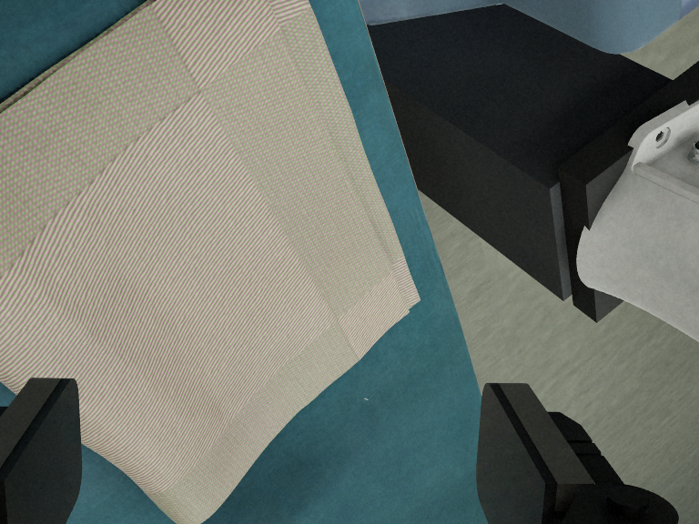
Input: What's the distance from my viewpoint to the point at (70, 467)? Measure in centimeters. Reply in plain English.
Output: The point at (70, 467) sits 14.3 cm from the camera.
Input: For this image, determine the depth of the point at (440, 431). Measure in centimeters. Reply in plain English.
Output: The camera sees the point at (440, 431) at a depth of 74.7 cm.
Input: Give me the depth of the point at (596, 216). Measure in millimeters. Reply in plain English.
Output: The point at (596, 216) appears at a camera distance of 652 mm.
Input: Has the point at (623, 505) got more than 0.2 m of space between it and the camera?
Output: nope
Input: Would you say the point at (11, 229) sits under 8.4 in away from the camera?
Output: nope
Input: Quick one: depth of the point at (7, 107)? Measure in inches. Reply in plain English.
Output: From the lens, the point at (7, 107) is about 14.5 in away.
